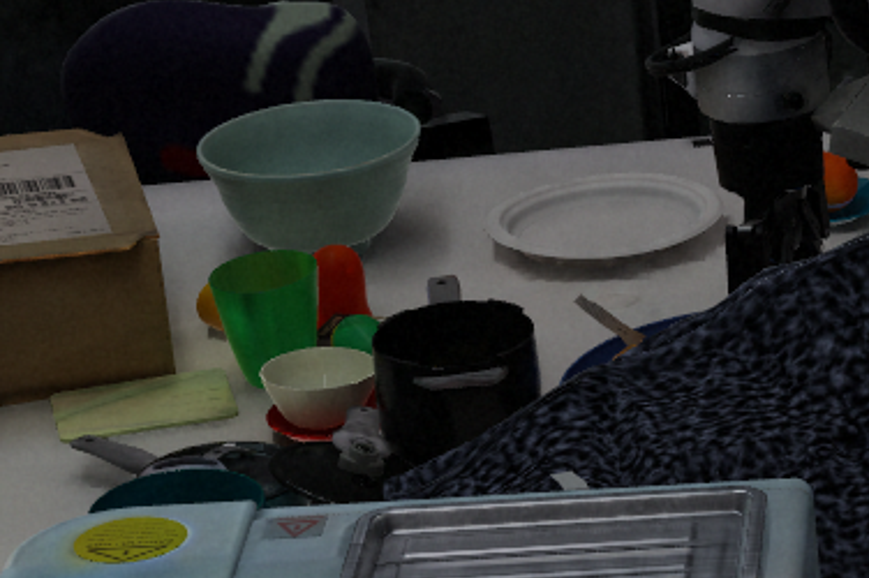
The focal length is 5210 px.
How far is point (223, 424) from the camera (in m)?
3.61
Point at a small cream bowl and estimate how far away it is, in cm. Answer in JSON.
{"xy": [294, 378], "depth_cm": 360.9}
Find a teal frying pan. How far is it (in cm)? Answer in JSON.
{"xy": [98, 449], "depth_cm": 352.1}
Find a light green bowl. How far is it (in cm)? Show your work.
Position in the image: (324, 186)
Endpoints: (210, 176), (406, 176)
Size in the image = 406 - 210 = 196 px
Real size: about 14.4 cm
Distance = focal length * real size / size in the image = 5210 * 14.4 / 196 = 382.8 cm
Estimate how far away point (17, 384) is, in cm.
367.1
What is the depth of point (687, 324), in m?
3.27
